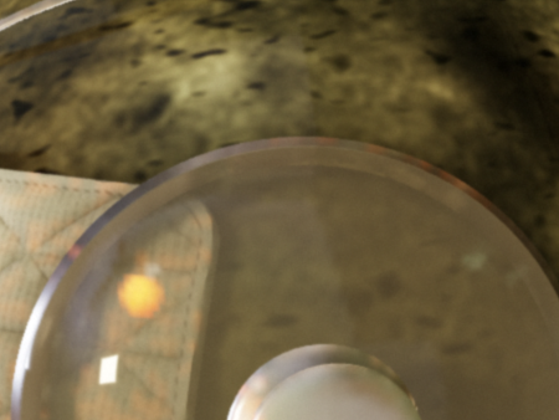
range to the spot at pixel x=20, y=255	6.2 inches.
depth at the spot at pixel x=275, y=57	7.6 inches.
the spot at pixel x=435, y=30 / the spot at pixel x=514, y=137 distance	2.5 inches.
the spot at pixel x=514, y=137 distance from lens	7.0 inches.
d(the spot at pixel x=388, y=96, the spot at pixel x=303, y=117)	1.5 inches.
